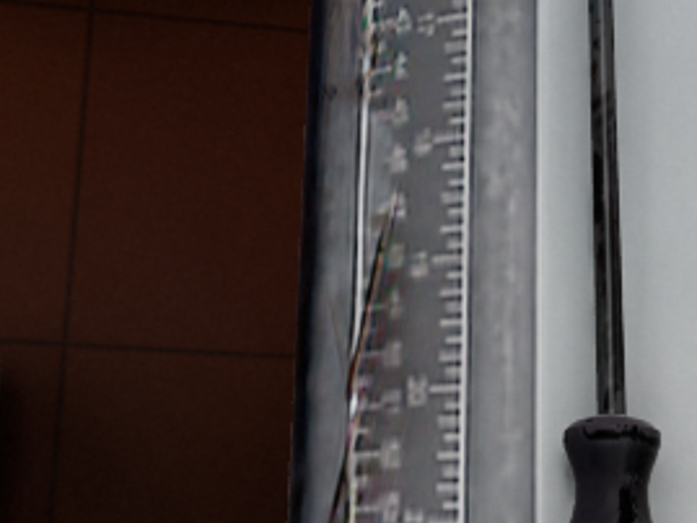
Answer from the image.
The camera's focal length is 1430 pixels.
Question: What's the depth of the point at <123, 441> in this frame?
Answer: 101.0 centimetres.

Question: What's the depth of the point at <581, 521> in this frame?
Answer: 24.8 centimetres.

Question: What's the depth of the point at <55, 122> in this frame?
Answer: 106.6 centimetres.

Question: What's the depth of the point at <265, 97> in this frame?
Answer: 109.2 centimetres.

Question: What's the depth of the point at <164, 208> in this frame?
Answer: 105.9 centimetres.

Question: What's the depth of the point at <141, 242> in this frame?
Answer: 105.0 centimetres.

